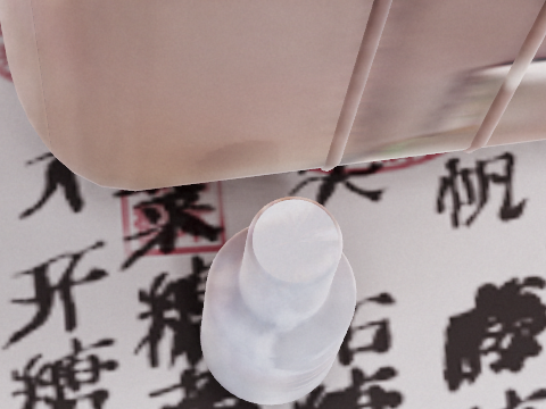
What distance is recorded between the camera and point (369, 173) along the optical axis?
49.6cm

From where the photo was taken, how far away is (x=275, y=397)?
0.47 meters

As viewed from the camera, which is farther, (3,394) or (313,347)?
(3,394)

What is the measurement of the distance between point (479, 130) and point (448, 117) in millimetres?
14

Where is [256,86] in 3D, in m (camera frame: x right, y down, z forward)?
(-0.003, -0.022, 0.403)

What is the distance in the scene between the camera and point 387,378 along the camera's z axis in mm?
484

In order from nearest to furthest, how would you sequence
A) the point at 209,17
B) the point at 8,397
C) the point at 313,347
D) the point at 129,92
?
the point at 209,17 < the point at 129,92 < the point at 313,347 < the point at 8,397

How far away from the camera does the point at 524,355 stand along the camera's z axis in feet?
1.60

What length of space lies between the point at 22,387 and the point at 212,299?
0.07 meters

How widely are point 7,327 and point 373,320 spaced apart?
0.08 metres

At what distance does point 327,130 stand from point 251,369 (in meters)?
0.05

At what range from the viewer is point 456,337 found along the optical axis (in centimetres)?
48.7

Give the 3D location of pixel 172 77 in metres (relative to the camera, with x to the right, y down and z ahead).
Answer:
(-0.018, -0.023, 0.390)

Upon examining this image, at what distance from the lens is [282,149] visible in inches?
17.57

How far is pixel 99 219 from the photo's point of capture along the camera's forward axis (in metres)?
0.49

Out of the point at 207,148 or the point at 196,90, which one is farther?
the point at 207,148

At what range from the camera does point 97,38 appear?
369 millimetres

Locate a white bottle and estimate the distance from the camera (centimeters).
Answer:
[281,283], 39.7 centimeters
